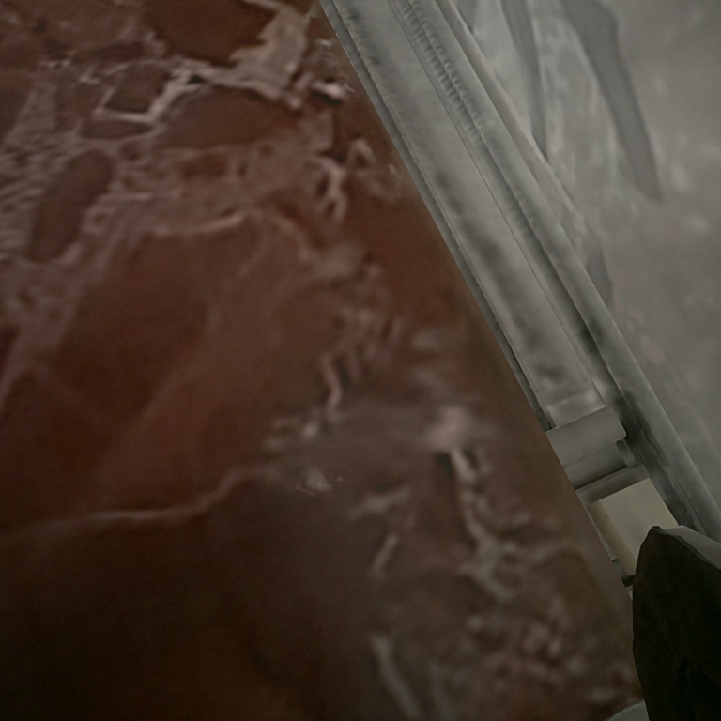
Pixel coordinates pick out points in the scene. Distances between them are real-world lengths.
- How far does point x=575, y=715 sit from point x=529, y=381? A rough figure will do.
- It comes to 11 cm.
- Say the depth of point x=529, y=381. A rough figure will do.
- It's about 27 cm away.
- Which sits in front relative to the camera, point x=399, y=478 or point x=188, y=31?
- It looks like point x=399, y=478 is nearer.
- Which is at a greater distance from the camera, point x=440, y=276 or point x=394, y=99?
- I'd go with point x=394, y=99.
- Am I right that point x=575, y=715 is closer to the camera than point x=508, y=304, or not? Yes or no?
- yes
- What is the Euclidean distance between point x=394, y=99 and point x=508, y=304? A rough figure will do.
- It comes to 9 cm.
